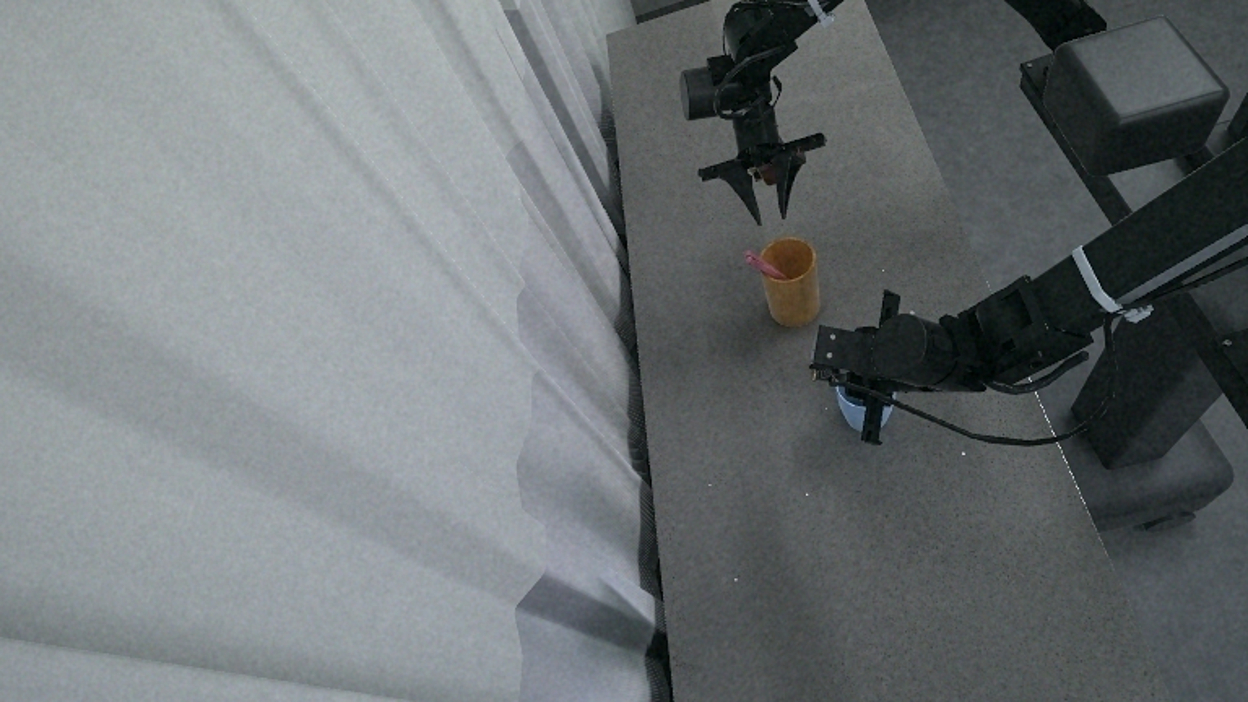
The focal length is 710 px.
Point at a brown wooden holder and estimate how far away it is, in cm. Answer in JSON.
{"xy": [790, 309], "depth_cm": 108.3}
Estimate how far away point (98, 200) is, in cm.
28.6
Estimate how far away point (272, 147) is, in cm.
42.3
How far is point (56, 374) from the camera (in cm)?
28.2
